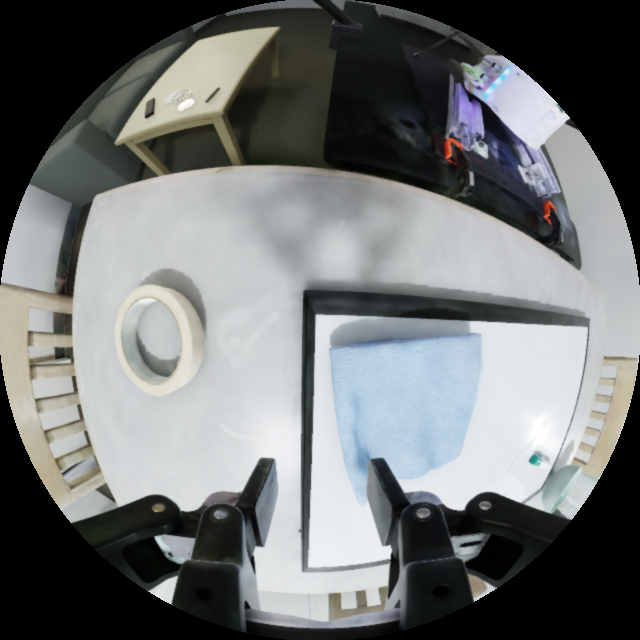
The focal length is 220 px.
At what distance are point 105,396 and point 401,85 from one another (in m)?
0.66

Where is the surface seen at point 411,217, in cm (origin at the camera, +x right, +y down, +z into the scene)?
(9.2, -10.3, 19.3)

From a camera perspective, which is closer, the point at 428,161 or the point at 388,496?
the point at 388,496

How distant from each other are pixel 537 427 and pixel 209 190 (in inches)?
22.00

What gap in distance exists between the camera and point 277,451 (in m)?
0.19

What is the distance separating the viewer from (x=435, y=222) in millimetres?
194

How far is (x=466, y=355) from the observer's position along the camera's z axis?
0.15 m

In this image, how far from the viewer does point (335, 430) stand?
182 mm

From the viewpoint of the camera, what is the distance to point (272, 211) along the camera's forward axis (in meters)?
0.18

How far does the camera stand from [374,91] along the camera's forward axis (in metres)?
0.21

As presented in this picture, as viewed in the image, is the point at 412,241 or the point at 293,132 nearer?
the point at 412,241

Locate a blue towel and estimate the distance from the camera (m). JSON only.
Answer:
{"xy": [413, 405], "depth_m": 0.166}

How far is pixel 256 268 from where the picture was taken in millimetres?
185

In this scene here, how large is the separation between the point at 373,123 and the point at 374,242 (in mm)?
198

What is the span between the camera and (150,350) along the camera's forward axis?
0.18 meters

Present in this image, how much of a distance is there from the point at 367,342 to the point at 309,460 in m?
0.12

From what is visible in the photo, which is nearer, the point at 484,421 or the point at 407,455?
the point at 407,455

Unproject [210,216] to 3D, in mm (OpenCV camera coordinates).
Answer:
(-106, -100, 180)
